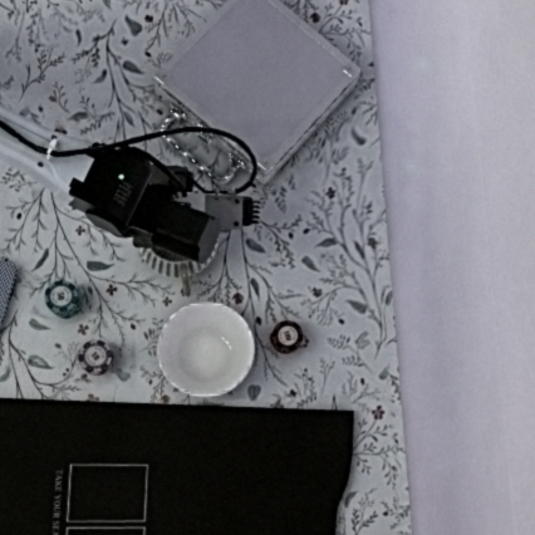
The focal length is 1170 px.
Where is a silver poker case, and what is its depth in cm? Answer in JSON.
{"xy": [261, 93], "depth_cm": 155.8}
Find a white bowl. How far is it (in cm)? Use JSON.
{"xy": [209, 367], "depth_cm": 152.6}
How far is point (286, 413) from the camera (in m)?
1.529
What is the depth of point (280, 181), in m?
1.601
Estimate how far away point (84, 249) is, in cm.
153.8
